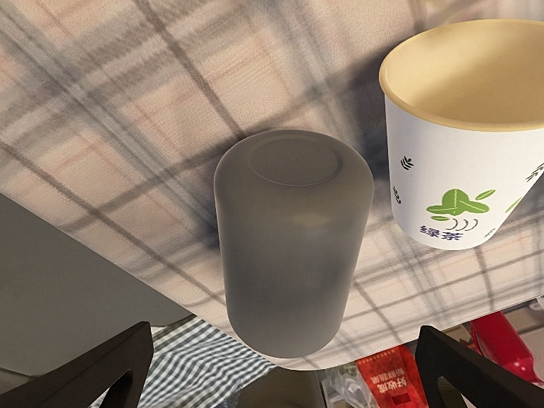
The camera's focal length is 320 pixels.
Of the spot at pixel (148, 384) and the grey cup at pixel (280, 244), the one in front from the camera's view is the grey cup at pixel (280, 244).
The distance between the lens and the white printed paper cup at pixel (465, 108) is 15.8 centimeters.
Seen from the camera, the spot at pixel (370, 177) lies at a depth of 12.9 centimeters.
